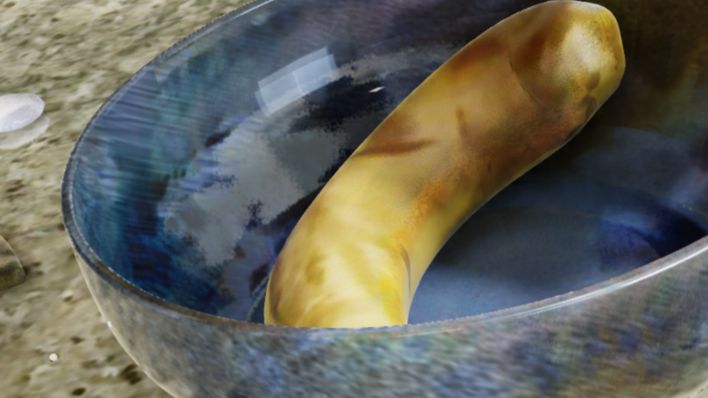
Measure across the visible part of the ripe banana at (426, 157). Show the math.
Physical span ~ 3.4 cm
Endpoints: (384, 119), (481, 206)
Apparent span = sqrt((481 - 384)**2 + (206 - 119)**2) = 130 px
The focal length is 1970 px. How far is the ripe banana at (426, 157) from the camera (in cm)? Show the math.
Distance = focal length * physical span / apparent span = 1970 * 3.4 / 130 = 51.5 cm
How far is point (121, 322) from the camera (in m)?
0.43
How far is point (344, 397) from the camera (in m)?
0.40
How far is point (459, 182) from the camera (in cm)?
49.4
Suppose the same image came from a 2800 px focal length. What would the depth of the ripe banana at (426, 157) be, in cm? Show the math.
Distance = focal length * physical span / apparent span = 2800 * 3.4 / 130 = 73.2 cm
